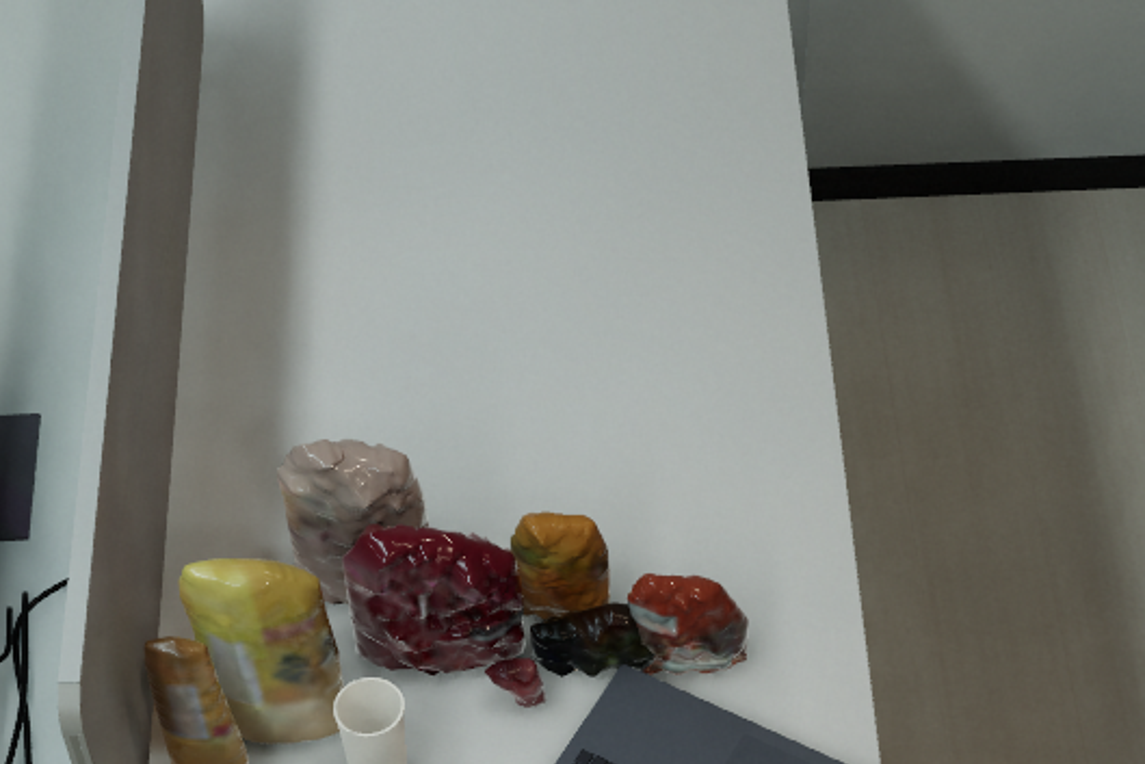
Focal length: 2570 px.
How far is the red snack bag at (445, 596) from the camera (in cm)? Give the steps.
Real size ~ 16.6 cm
Edges: (348, 602), (521, 593)
Size in the image = sqrt((521 - 348)**2 + (602 - 593)**2) = 173 px
Distance = focal length * real size / size in the image = 2570 * 16.6 / 173 = 246.6 cm
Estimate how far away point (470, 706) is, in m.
2.51
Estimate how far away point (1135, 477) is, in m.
3.67
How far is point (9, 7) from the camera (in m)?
3.09
